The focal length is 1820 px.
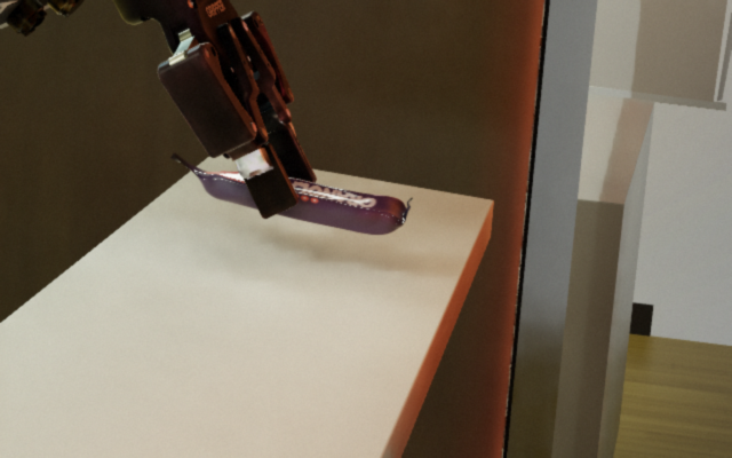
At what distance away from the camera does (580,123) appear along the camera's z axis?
85.24 inches

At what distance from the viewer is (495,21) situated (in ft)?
4.543

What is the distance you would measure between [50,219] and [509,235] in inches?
14.85

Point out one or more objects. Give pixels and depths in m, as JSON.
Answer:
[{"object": "purple snack bar", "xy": [325, 212], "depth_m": 0.982}]

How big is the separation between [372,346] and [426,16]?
0.563 meters

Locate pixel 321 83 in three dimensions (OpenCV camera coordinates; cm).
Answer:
(-3.4, -11.4, 142.1)

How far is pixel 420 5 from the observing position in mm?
1392

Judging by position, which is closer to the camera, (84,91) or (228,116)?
(228,116)

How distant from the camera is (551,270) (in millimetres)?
1879

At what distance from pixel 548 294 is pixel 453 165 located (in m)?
0.477

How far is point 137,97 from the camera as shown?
145.2 centimetres

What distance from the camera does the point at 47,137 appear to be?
147.4 cm

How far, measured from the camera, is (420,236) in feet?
3.567

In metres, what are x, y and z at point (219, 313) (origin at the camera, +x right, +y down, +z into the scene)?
(-0.072, 0.041, 0.895)

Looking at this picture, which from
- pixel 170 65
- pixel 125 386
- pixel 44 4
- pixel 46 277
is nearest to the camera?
pixel 125 386

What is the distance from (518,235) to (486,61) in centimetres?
13.9

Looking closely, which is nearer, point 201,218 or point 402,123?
point 201,218

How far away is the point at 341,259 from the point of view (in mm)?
1016
